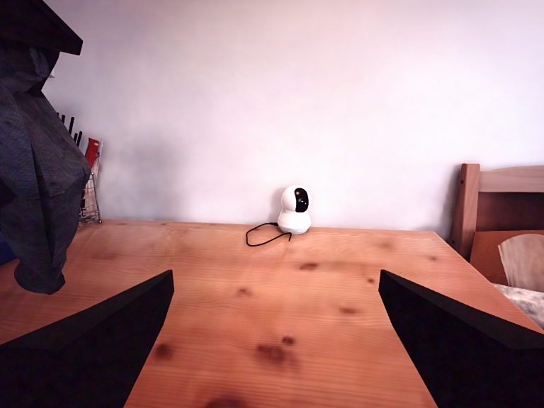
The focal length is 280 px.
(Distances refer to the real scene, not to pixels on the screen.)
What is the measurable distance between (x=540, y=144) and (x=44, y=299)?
3.390ft

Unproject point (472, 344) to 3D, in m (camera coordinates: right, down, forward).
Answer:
(0.052, 0.036, 0.072)

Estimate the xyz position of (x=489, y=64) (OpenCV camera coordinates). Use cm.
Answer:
(47.7, -30.4, 61.6)

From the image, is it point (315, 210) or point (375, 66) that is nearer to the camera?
point (375, 66)

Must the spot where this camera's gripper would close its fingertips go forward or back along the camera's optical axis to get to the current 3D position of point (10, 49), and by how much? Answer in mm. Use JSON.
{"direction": "forward", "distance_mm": 43}

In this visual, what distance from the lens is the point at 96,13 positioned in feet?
2.25

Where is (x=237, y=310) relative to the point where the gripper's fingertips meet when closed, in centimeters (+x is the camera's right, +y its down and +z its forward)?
(-5.2, 12.0, 27.9)

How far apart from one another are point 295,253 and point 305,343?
0.25 metres

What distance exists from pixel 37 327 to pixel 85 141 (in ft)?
1.77

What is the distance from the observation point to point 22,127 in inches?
6.33

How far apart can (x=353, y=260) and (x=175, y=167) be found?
0.53 metres

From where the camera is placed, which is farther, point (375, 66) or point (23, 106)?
point (375, 66)

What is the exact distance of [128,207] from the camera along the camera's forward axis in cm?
81.7

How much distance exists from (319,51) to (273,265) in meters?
0.50

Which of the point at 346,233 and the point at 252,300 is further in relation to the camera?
the point at 346,233

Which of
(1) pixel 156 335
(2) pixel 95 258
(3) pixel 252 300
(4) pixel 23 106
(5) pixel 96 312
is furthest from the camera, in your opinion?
(2) pixel 95 258

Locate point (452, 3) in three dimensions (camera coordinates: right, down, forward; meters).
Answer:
(0.383, -0.424, 0.595)

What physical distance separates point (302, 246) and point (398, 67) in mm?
464

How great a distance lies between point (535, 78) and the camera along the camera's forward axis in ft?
2.01

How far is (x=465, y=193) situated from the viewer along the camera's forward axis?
25.69 inches

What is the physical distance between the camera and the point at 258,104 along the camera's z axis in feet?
2.28

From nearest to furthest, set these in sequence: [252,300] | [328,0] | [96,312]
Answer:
[96,312], [252,300], [328,0]

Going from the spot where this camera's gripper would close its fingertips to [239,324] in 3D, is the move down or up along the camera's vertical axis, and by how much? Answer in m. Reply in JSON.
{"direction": "down", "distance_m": 0.128}

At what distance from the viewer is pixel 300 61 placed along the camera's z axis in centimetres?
65.9

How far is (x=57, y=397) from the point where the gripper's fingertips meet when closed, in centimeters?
7.7

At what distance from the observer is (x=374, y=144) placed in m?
0.69

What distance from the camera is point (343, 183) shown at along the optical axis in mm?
721
